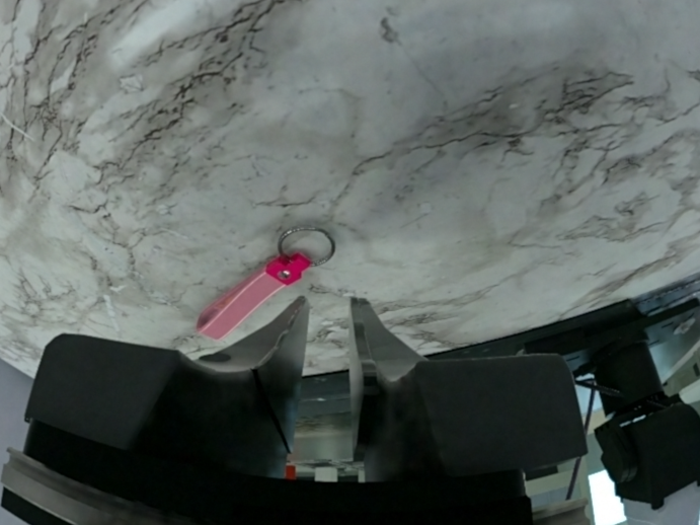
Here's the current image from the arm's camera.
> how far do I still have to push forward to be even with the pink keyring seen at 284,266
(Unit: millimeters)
Approximately 35mm.
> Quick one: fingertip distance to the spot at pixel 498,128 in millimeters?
Approximately 99mm.
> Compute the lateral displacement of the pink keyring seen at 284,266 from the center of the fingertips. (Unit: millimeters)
Left 27mm.
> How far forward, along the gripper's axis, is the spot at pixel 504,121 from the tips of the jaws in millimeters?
Approximately 47mm.
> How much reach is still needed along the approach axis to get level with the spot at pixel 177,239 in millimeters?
Approximately 41mm.
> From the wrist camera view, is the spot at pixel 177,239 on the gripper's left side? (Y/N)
Y.
